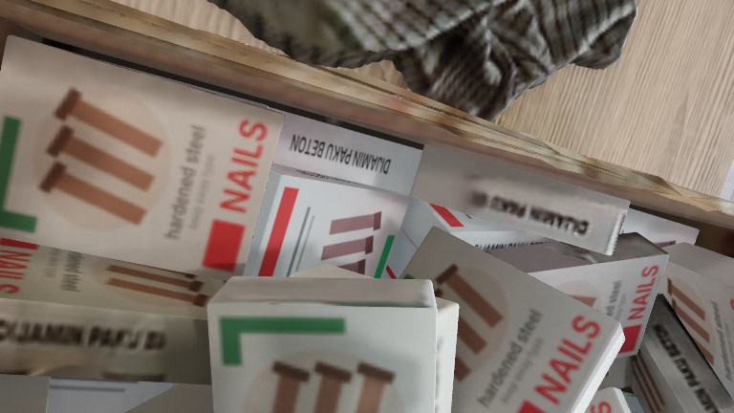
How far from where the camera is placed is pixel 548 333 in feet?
0.684

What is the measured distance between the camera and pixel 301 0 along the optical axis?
0.971 feet

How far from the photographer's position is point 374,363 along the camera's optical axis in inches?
6.21

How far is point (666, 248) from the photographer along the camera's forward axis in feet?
1.061

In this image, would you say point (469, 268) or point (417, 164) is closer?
point (469, 268)

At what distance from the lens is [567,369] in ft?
0.655

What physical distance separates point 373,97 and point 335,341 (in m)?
0.077

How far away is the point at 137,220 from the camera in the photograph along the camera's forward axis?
0.628 ft

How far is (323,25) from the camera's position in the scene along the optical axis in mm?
304

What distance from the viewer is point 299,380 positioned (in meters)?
0.160

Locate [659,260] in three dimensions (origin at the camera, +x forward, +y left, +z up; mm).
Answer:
(276, -152, -28)

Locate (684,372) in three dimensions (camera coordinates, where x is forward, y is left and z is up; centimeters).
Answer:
(28.6, -17.1, -8.9)

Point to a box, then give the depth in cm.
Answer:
[173,207], 19.4 cm

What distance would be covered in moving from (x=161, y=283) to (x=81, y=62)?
81 millimetres

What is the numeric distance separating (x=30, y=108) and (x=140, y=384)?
113 mm

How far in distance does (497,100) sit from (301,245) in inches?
7.30

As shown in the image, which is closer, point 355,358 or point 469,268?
point 355,358

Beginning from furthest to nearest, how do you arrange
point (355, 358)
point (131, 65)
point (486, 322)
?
point (131, 65), point (486, 322), point (355, 358)
